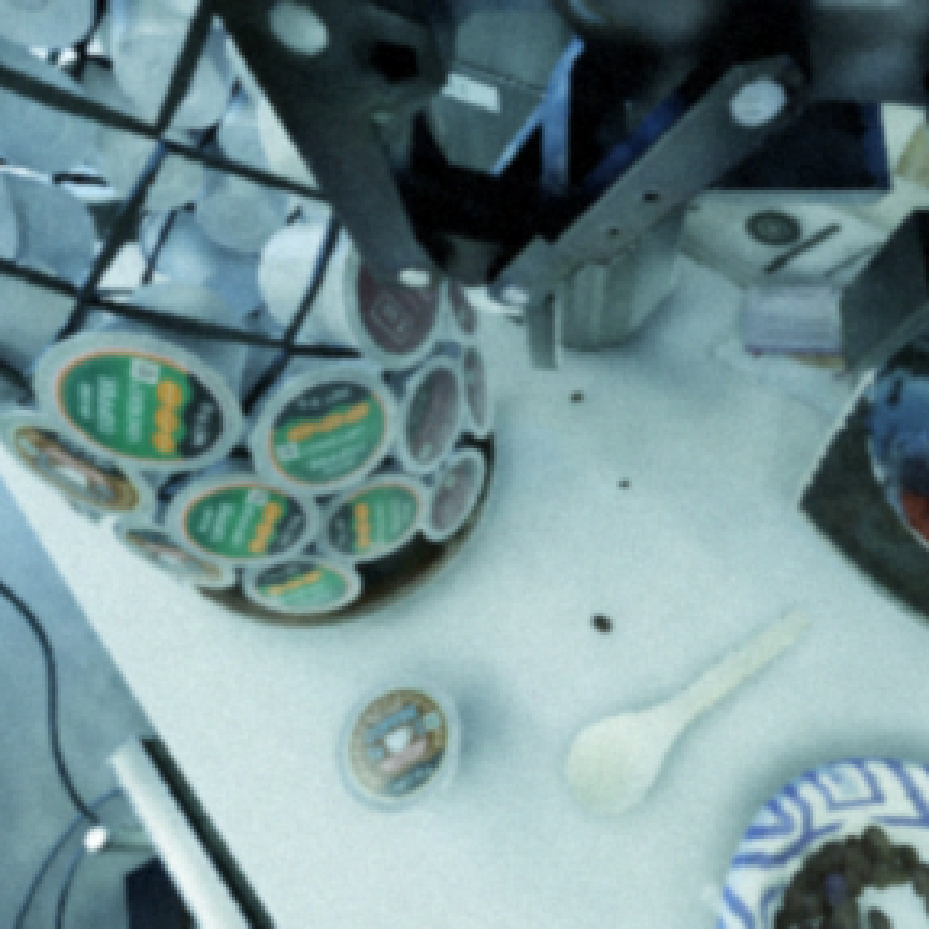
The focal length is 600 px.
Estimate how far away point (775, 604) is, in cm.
32.0
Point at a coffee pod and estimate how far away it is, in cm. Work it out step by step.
Location: (420, 733)
Edge pixels: (335, 745), (461, 745)
Span in pixels = 461 - 335 = 126 px
Real span: about 5.1 cm
Distance = focal length * real span / span in pixels = 600 * 5.1 / 126 = 24.3 cm
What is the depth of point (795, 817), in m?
0.235
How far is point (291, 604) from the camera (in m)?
0.280
